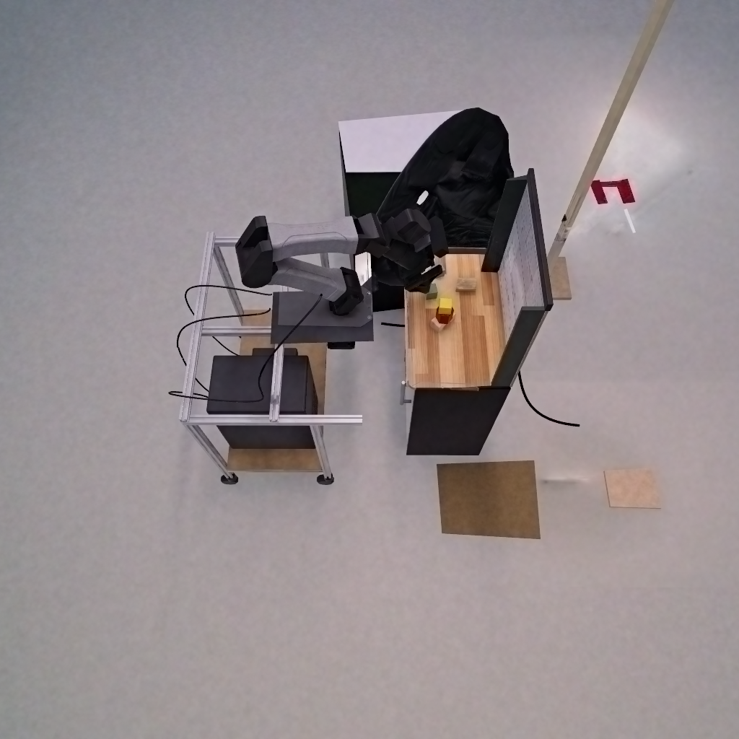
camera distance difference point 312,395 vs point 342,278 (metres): 0.29
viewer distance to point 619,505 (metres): 1.88
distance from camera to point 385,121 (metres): 1.93
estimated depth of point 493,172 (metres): 1.79
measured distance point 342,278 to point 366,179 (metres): 0.55
